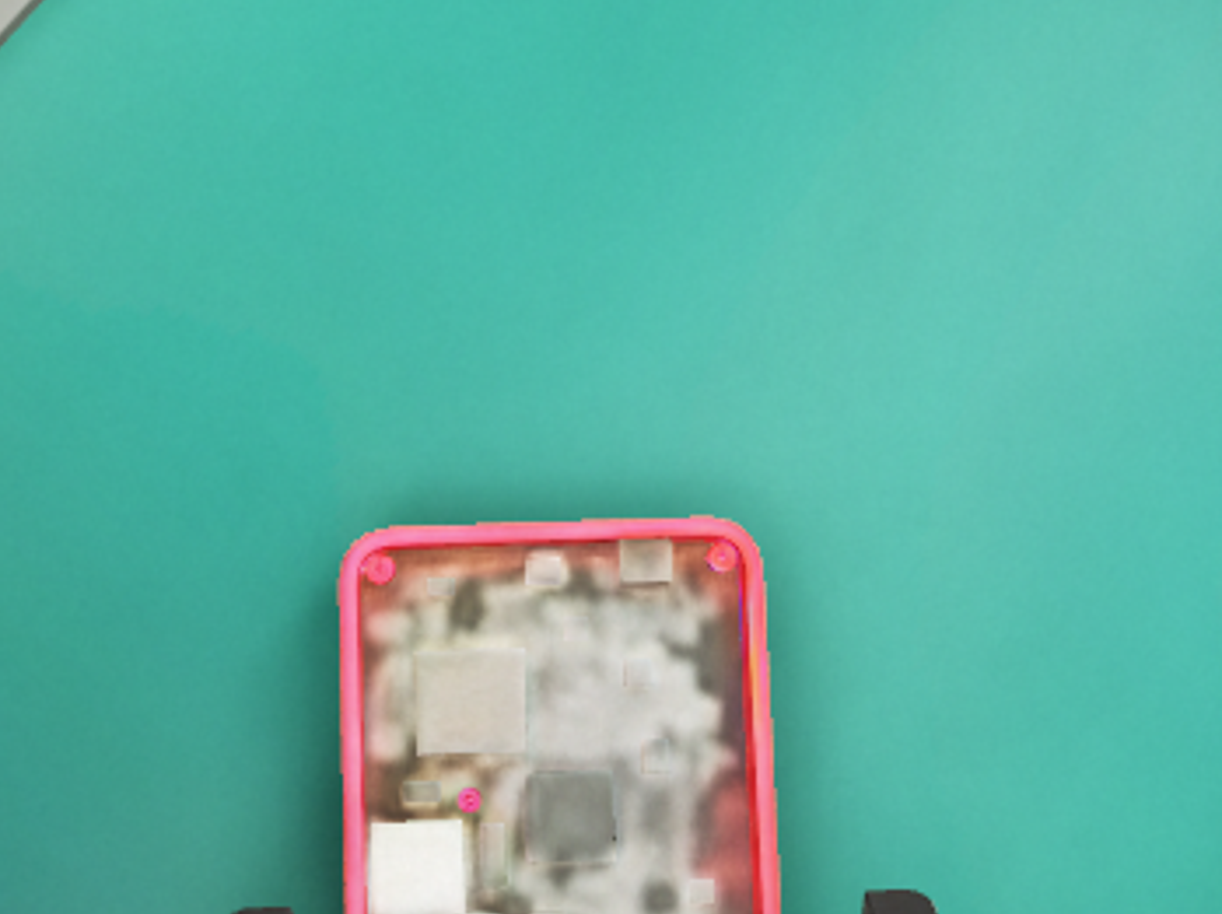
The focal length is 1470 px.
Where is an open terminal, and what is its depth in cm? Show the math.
Location: (488, 691)
Edge pixels: (347, 903), (780, 885)
Apparent size = √((780 - 347)² + (903 - 885)²) = 433 px
Physical size ≈ 6.2 cm
Depth = focal length · physical size / apparent size = 1470 · 6.2 / 433 = 21.0 cm
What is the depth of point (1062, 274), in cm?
23.4
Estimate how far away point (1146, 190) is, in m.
0.236
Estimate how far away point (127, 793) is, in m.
0.224
